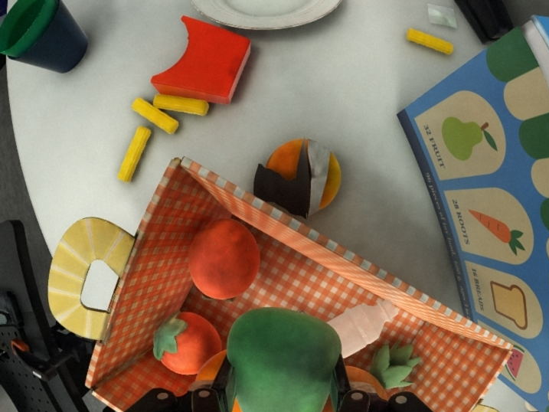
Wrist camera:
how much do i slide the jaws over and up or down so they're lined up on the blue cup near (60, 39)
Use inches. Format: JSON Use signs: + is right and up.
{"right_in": -8.8, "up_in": 10.2}
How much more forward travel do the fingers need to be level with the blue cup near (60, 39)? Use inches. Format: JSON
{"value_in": 1.4}
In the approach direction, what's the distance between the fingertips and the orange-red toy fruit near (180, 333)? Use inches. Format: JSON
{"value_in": 1.2}
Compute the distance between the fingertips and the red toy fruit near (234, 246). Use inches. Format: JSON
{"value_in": 3.1}
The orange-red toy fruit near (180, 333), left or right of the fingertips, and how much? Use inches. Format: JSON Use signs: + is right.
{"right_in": -3.0}
